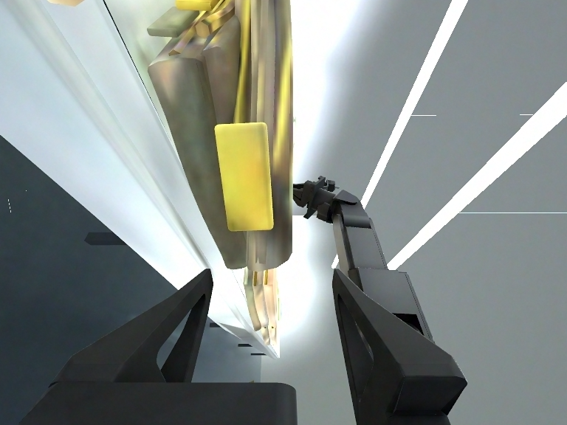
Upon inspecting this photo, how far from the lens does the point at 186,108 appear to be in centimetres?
22.2

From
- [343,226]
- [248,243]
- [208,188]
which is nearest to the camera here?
[248,243]

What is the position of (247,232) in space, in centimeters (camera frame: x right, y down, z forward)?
(-2.3, 1.3, 15.1)

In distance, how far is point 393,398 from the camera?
0.242 ft

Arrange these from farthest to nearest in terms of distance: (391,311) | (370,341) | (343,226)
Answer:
(343,226)
(391,311)
(370,341)

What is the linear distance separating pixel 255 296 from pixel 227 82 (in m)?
0.652

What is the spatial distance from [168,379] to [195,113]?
0.687 ft

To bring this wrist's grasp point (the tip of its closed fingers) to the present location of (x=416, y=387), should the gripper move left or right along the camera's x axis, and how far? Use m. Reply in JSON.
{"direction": "right", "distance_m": 0.047}

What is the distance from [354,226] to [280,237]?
39.3 cm

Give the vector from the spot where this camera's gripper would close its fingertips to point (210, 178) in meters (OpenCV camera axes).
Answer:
(-0.084, -0.082, 0.143)

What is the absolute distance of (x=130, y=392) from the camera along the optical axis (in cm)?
6.4

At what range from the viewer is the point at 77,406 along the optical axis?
6.2 centimetres

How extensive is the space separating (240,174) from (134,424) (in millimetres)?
89

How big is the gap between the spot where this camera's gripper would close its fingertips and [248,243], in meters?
0.025

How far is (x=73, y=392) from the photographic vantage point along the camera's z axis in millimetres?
64

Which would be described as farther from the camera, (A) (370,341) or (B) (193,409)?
(A) (370,341)

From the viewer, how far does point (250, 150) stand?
0.106 m

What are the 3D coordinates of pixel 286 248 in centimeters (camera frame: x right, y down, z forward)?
(0.2, 2.1, 13.8)

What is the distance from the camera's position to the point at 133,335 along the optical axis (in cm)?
8.3

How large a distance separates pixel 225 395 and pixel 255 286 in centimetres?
65.8

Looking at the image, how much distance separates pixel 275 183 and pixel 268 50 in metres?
0.086

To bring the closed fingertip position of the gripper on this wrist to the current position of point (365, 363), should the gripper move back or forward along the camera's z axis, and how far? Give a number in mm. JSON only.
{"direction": "back", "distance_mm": 32}

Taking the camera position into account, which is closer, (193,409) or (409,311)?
(193,409)

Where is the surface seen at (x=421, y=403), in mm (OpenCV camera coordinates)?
(44, 62, 76)

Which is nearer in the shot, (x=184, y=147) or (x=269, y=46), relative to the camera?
(x=269, y=46)

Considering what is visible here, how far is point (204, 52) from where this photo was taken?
198mm

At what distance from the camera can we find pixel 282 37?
154mm
